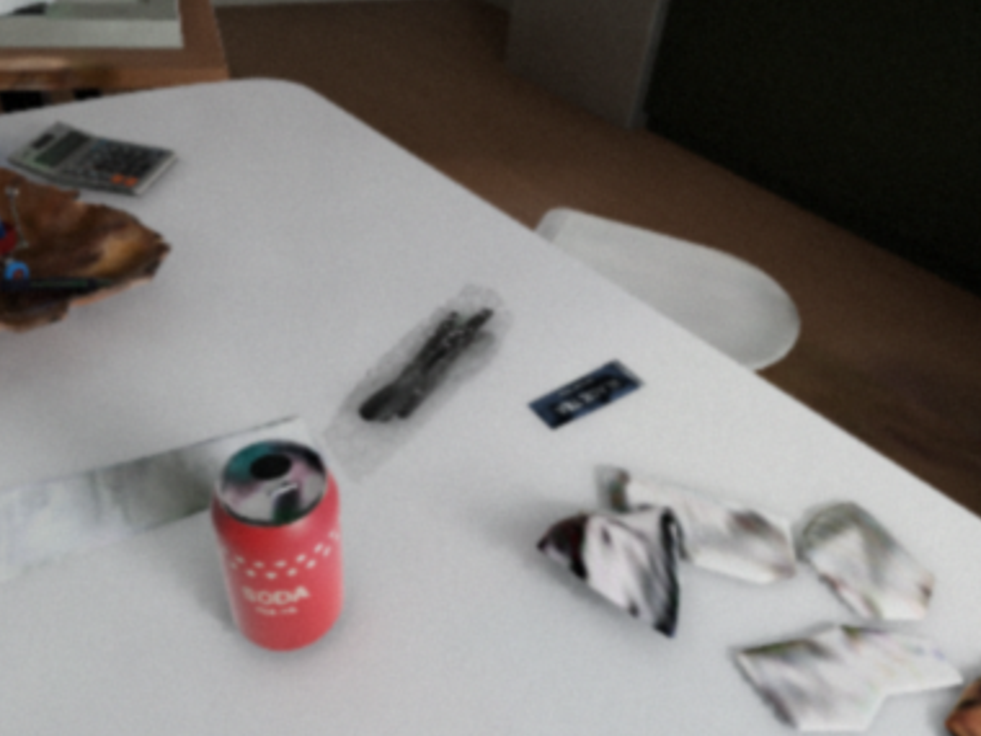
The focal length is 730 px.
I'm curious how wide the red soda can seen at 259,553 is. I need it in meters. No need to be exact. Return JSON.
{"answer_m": 0.06}

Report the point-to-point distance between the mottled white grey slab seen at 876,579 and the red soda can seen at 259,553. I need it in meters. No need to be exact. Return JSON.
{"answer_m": 0.41}

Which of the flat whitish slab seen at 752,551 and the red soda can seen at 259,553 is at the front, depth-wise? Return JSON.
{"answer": "red soda can"}

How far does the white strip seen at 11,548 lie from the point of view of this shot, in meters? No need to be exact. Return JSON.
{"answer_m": 0.46}

